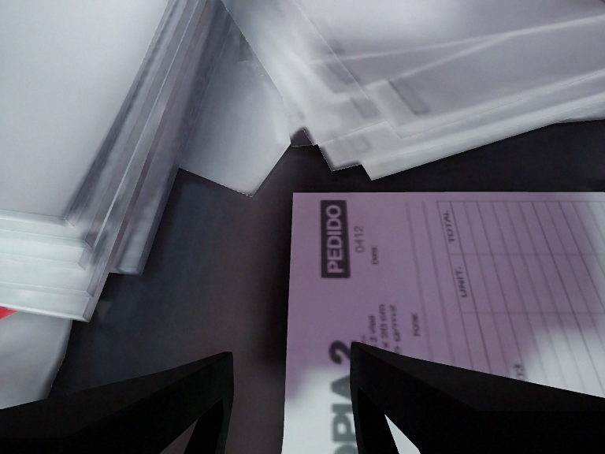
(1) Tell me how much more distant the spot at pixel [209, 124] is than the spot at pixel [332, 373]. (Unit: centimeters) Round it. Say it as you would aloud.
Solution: Seven centimetres.
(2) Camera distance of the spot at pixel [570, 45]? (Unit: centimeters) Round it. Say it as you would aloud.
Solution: Twenty-two centimetres.
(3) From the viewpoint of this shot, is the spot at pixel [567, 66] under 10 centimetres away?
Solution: No.
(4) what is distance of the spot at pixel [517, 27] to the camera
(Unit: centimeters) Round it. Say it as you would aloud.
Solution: Twenty-three centimetres.
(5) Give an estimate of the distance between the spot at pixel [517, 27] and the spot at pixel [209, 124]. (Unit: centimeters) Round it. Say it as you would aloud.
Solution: Nineteen centimetres.
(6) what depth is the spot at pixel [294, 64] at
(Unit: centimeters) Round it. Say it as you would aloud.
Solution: Twenty centimetres.
